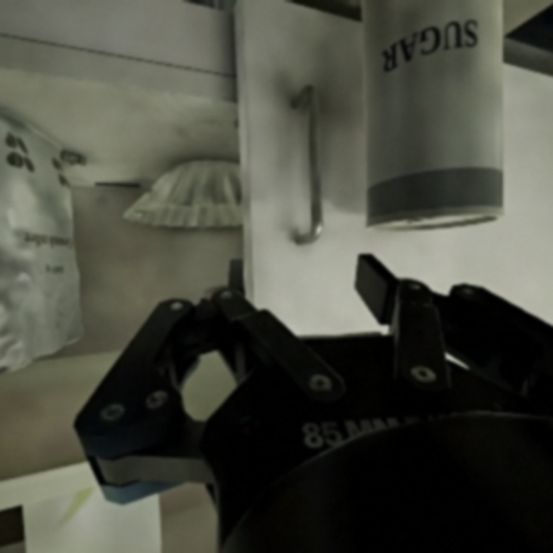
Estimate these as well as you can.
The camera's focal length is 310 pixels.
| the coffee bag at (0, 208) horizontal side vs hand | left |
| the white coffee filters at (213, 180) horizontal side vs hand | left |
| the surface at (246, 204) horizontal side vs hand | left |
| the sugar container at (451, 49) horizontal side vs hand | right |
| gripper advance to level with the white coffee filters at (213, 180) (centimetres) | 20.2 |
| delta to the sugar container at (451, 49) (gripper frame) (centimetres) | 7.9 to the right; 10.9 up; 3.1 forward |
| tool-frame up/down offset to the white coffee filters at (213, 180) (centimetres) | 2.0 up |
